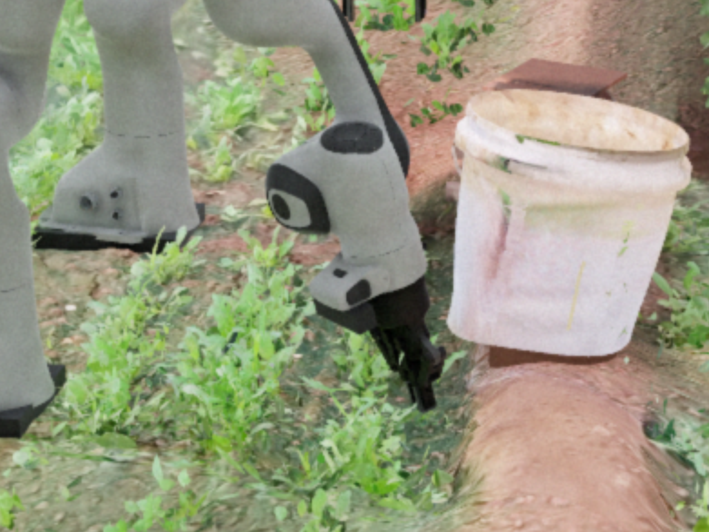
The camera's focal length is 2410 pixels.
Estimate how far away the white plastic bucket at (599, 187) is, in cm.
274.3
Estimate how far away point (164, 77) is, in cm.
327.2
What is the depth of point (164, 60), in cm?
325.7
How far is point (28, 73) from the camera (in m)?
2.648
